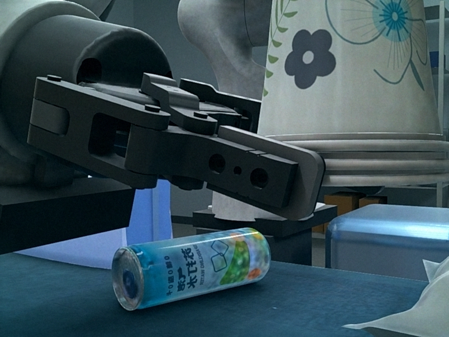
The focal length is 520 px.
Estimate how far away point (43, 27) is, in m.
0.248
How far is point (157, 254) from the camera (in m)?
0.441
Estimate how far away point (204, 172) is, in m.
0.171
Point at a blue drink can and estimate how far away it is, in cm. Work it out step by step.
Pixel: (208, 270)
Edges: (112, 282), (269, 247)
Span in pixels = sqrt((269 - 112)^2 + (282 - 247)^2) = 161 px
Real span ≈ 15.1 cm
Distance from the camera = focal length * real span / span in pixels = 520 * 15.1 / 161 = 48.8 cm
